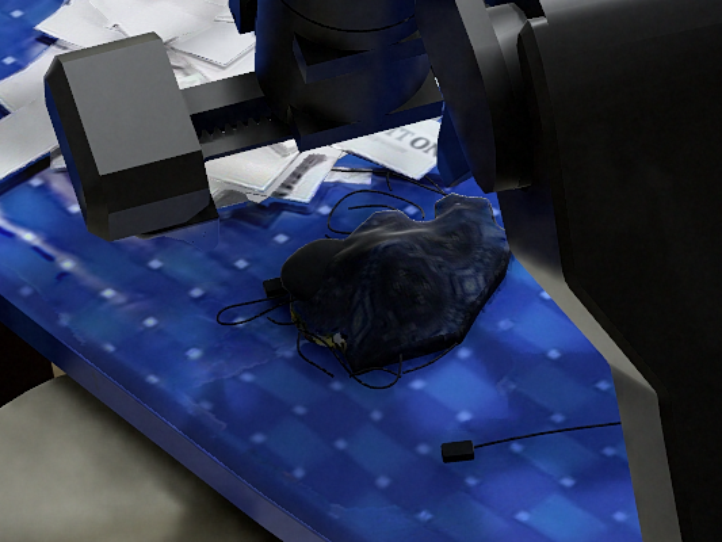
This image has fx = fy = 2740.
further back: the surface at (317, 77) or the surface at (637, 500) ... The surface at (317, 77)
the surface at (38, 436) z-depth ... 1003 millimeters
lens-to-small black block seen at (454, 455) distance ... 939 millimeters
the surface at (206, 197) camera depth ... 873 millimeters
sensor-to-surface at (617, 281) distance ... 508 millimeters
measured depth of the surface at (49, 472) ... 989 millimeters
